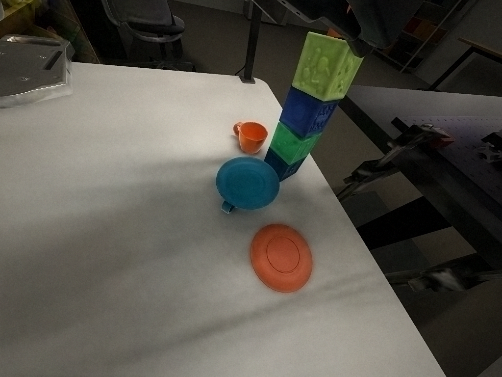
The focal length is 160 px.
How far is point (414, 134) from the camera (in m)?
0.229
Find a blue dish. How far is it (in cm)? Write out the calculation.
Position in the image: (244, 177)
Opposite edges: (216, 183), (279, 183)
Apparent span = 279 − 216 = 63 px
True span ≈ 9.7 cm
Distance from the camera = focal length × true span / apparent span = 160 × 9.7 / 63 = 24.6 cm
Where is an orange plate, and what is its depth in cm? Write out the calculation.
Position in the image: (281, 258)
Opposite edges: (260, 279), (302, 237)
Apparent span = √((302 − 260)² + (279 − 237)²) = 59 px
True span ≈ 9.2 cm
Distance from the camera = focal length × true span / apparent span = 160 × 9.2 / 59 = 24.9 cm
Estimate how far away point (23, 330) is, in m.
0.161
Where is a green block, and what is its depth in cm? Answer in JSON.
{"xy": [292, 145], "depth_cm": 26.2}
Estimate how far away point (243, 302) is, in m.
0.208
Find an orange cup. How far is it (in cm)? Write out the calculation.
Position in the image: (253, 132)
Opposite edges: (246, 122), (259, 150)
Apparent span = √((259 − 246)² + (150 − 122)²) = 31 px
True span ≈ 6.4 cm
Distance from the camera = focal length × true span / apparent span = 160 × 6.4 / 31 = 33.0 cm
